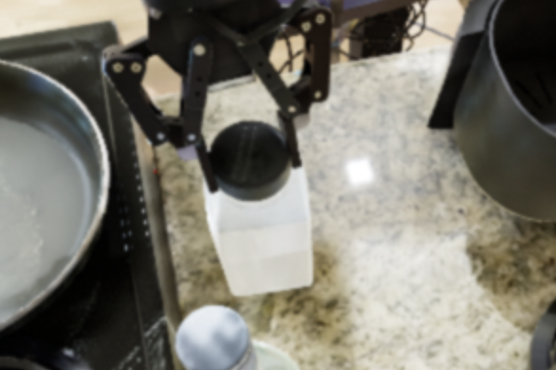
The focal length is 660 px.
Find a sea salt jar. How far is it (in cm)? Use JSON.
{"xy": [245, 240], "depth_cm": 48.0}
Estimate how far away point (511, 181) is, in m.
0.593
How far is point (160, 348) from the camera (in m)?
0.518
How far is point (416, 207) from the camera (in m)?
0.649
